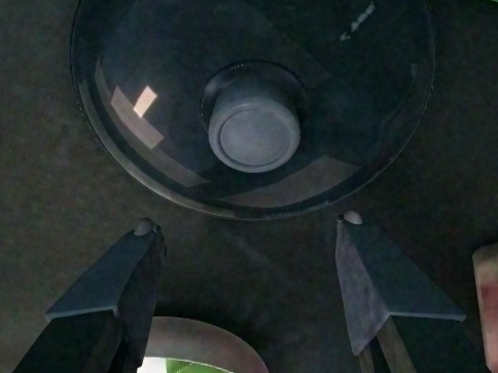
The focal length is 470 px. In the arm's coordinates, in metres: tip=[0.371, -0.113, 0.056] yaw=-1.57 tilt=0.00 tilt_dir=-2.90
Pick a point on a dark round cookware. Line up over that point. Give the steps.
Dark round cookware: pixel (267, 48)
Where the gripper would land: (250, 157)
Gap right in the picture ≈ 0.004 m
Gap up in the picture ≈ 0.026 m
Picture right, in the arm's axes = (cos(yaw), sin(yaw)) = (cos(-1.57), sin(-1.57)) = (0.001, -1.000)
Picture up, in the arm's axes = (-sin(yaw), cos(yaw)) = (1.000, 0.001)
Move = gap right · picture right + gap up · picture up = 0.004 · (0.001, -1.000) + 0.026 · (1.000, 0.001) = (0.026, -0.004) m
Goal = tip + move = (0.371, -0.113) + (0.026, -0.004) = (0.397, -0.117) m
Length of the move = √(0.026² + (-0.004)²) = 0.026 m
Lined up already (within 0.02 m)? 0.026 ≥ 0.02, so no
